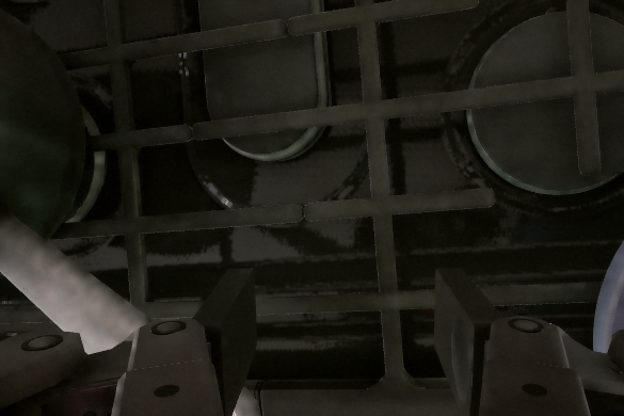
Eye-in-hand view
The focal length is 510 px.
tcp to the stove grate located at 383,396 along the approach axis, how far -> 121 mm
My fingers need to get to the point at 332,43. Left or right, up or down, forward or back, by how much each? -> left 7 mm, then up 100 mm, then forward 220 mm
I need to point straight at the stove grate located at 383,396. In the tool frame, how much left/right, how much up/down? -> right 21 mm, then down 96 mm
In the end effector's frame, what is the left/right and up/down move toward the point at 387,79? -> right 29 mm, then up 76 mm
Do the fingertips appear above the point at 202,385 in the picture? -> yes
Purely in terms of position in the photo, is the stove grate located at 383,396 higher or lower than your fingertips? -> lower
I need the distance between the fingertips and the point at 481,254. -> 206 mm
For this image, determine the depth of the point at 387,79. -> 333 mm
